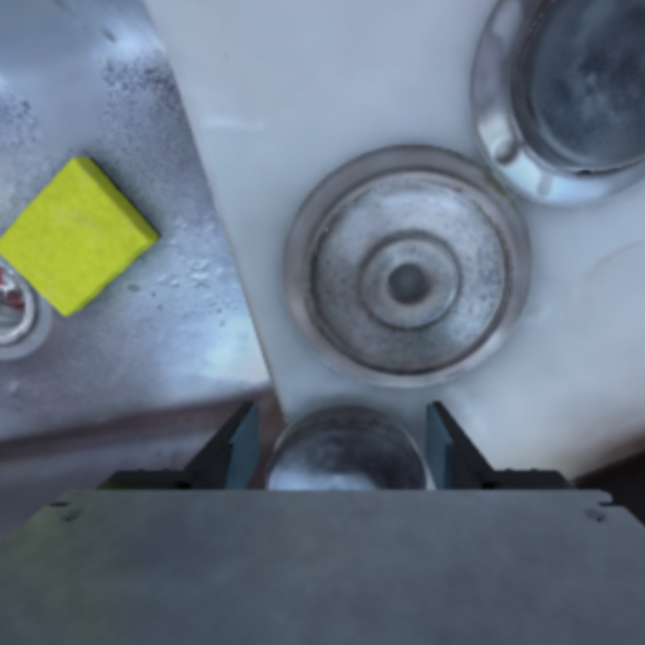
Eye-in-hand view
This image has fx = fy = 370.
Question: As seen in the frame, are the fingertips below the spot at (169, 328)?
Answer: Yes

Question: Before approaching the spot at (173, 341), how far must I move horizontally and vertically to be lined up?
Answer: Left by 154 mm, up by 10 mm

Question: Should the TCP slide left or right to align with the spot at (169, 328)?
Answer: Left

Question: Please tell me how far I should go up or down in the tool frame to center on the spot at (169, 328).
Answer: Up by 22 mm

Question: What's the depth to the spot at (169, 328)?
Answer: 327 mm

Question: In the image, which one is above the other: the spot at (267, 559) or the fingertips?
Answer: The fingertips

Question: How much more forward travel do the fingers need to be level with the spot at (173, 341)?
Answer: 149 mm

